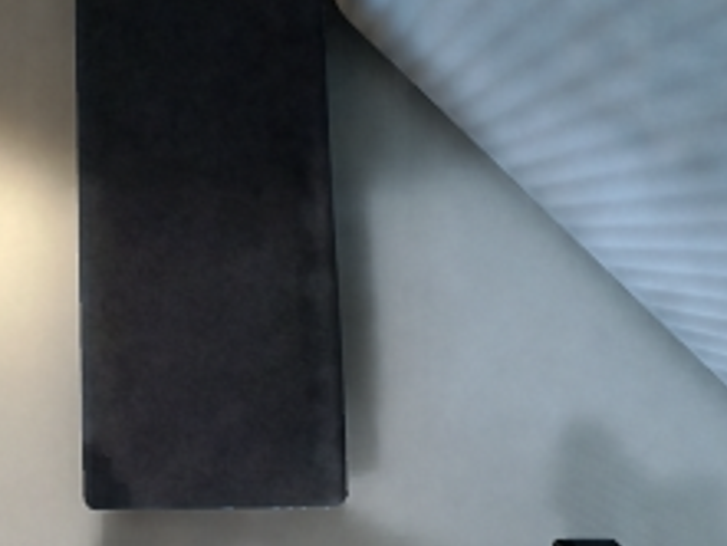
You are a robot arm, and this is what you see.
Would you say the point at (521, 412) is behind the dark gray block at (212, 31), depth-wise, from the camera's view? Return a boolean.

True

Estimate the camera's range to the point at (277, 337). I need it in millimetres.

135

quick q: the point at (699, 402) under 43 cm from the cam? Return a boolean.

True

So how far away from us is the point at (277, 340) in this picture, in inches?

5.3

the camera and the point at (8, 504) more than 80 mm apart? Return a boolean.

True

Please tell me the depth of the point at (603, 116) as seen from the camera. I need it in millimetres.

119

